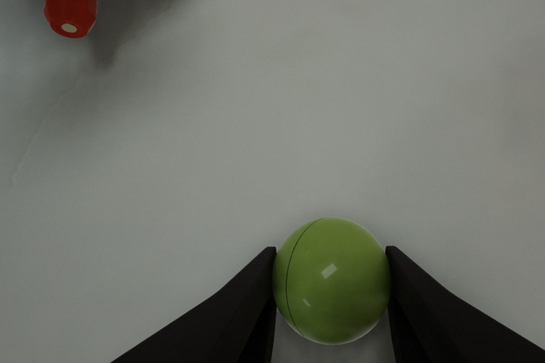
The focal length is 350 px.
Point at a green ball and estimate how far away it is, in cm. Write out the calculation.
Location: (352, 291)
Edges: (272, 280), (391, 280)
Size in the image = 391 - 272 = 119 px
True size ~ 3.2 cm
Depth = focal length * true size / size in the image = 350 * 3.2 / 119 = 9.4 cm
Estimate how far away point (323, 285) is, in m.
0.087
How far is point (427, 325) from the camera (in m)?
0.067
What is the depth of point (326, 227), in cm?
9.7
